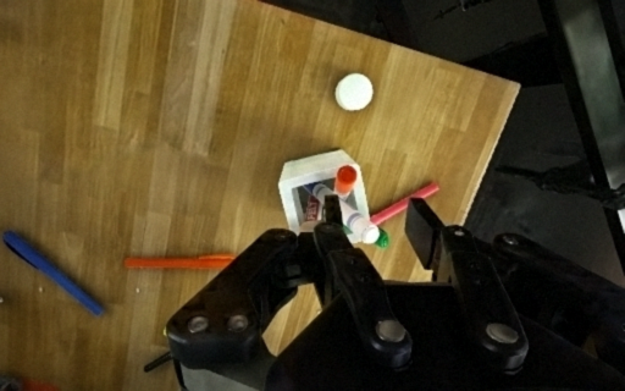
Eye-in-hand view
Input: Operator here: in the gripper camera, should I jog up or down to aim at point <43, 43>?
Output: up
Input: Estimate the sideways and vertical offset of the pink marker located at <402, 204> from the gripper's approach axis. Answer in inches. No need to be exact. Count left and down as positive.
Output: -3, +3
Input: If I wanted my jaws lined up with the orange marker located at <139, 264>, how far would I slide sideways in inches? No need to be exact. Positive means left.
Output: +9
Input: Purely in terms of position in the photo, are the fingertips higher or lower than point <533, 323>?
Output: higher
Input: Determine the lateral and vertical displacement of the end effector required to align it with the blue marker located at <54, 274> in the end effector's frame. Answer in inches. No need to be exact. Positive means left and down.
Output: +13, +6
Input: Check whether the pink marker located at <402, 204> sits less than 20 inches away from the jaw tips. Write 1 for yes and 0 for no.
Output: 1
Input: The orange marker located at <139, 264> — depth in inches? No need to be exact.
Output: 14
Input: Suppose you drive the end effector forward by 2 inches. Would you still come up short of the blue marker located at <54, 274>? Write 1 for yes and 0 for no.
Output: 1
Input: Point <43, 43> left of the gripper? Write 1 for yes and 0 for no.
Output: 1
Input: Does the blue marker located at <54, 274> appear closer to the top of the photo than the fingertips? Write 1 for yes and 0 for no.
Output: 0
